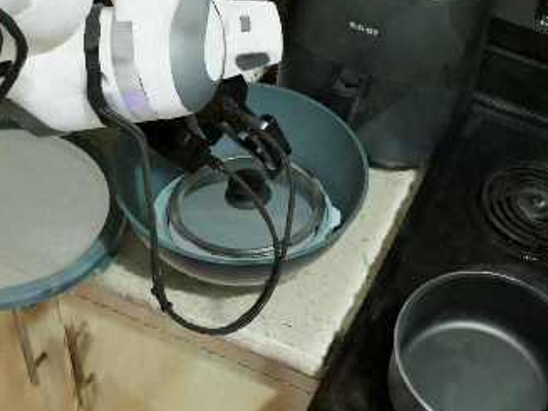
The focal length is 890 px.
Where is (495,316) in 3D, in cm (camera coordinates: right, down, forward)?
(24.3, 12.2, 96.0)

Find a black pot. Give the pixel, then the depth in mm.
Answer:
[500,343], 959 mm

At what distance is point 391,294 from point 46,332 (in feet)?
1.78

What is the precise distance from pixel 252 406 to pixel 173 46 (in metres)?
0.63

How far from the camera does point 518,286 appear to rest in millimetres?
912

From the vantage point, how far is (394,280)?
1.03m

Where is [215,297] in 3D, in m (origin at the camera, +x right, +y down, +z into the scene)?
(-0.069, 0.109, 1.064)

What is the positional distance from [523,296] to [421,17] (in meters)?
0.35

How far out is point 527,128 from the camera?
47.96 inches

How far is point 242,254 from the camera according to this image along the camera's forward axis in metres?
1.03

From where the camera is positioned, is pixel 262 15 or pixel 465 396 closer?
pixel 262 15

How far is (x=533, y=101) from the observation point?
1.22m

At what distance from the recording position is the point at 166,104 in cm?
72.6

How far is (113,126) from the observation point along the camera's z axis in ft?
2.47

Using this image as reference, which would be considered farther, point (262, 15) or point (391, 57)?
point (391, 57)

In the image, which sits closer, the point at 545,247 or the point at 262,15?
the point at 262,15

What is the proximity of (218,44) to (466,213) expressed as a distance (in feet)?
1.57

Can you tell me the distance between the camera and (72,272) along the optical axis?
3.458 feet
